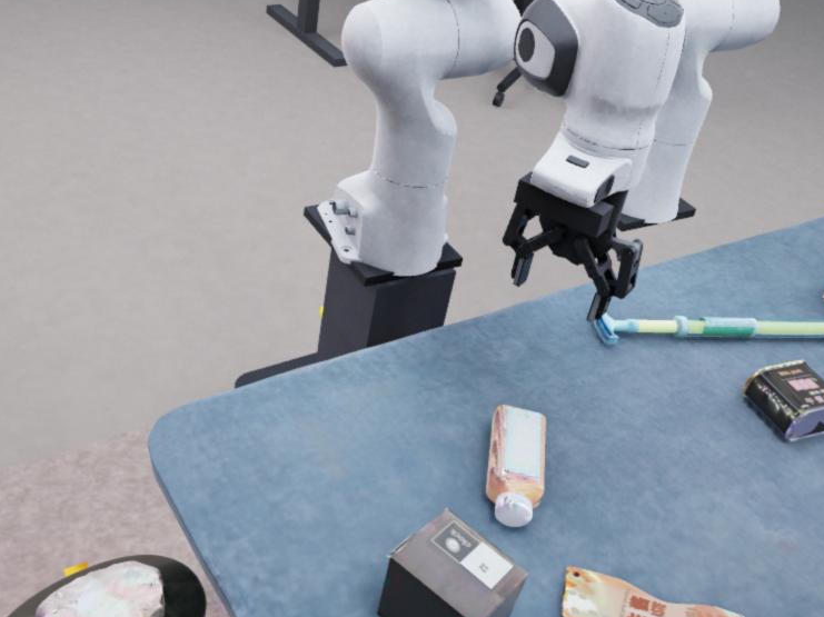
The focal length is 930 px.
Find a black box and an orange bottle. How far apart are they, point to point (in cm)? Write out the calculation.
Black box: pixel (425, 575), depth ≈ 84.4 cm
Orange bottle: pixel (515, 469), depth ≈ 103.3 cm
Difference in the image plane ≈ 13.3 cm
Depth difference = 103.3 - 84.4 = 18.9 cm
Total distance = √(difference in the image plane² + depth difference²) = √(13.3² + 18.9²) = 23.1 cm
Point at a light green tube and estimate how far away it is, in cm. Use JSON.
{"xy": [791, 327], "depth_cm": 135.8}
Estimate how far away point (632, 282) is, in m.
0.97
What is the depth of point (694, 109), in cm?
147.1
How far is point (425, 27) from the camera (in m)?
1.14
